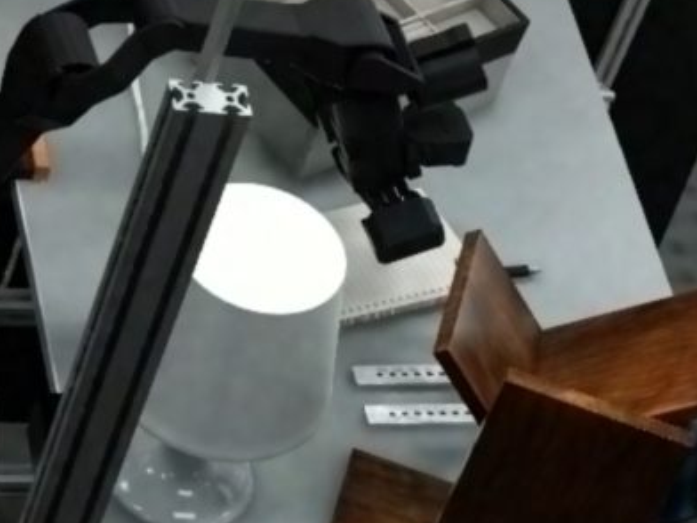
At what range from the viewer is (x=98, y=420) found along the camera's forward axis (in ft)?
7.407

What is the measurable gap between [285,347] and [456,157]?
0.393 meters

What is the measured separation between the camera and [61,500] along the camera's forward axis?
2.321 metres

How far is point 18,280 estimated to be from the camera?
3.533m

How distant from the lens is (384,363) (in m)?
2.835

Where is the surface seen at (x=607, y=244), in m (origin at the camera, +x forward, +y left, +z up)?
(3.016, -0.242, 0.016)

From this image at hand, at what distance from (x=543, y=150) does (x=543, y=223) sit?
0.325 feet

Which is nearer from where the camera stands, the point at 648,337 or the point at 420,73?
the point at 648,337

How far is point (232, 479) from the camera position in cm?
267.3

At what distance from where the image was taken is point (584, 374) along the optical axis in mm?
2534

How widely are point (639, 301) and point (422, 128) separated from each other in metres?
0.320

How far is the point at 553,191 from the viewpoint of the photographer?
9.997 ft

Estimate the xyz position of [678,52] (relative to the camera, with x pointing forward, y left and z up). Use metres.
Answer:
(3.444, -0.352, 0.223)

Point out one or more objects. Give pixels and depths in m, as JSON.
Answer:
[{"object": "metal book stand", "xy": [384, 410], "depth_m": 2.788}]

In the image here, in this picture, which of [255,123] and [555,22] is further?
[555,22]

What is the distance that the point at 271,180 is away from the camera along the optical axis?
295.5cm

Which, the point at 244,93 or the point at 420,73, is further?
the point at 420,73

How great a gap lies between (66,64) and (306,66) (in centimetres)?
21.3
